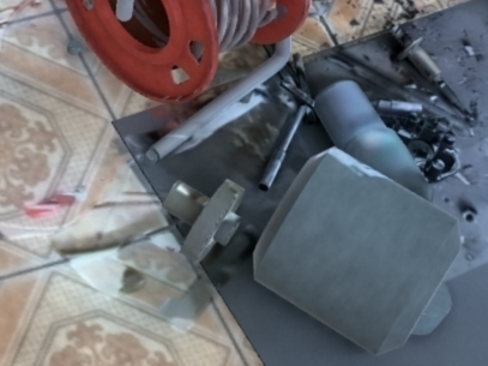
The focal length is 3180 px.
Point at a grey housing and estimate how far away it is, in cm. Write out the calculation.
Position in the image: (342, 237)
Edge pixels: (279, 204), (432, 296)
Size in pixels = √((432 - 279)² + (296 - 204)²) = 179 px
Actual size ≈ 18.3 cm
Depth = focal length × actual size / size in pixels = 3180 × 18.3 / 179 = 325.1 cm
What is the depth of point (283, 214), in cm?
328.0
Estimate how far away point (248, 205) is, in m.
3.450
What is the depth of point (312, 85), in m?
3.573
